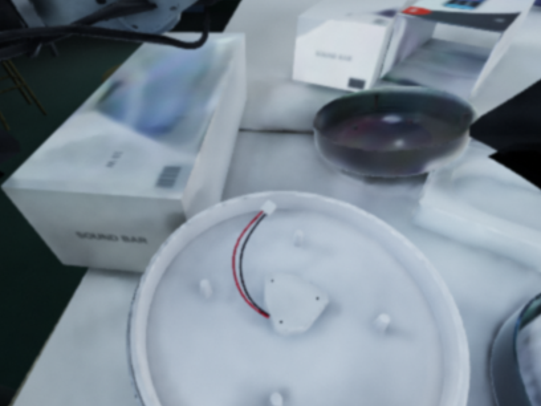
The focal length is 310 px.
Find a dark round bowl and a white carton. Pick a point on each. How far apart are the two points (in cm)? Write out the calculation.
Dark round bowl: pixel (382, 114), depth: about 43.0 cm
White carton: pixel (340, 59), depth: about 49.0 cm
Offset in the image plane: about 11.8 cm
Depth offset = 49.0 - 43.0 = 6.0 cm
Distance = sqrt(offset in the image plane^2 + depth offset^2) = sqrt(11.8^2 + 6.0^2) = 13.2 cm
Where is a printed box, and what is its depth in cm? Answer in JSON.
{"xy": [450, 7], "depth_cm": 48.8}
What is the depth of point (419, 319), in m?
0.168
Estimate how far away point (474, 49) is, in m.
0.615
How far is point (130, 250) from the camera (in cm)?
25.6
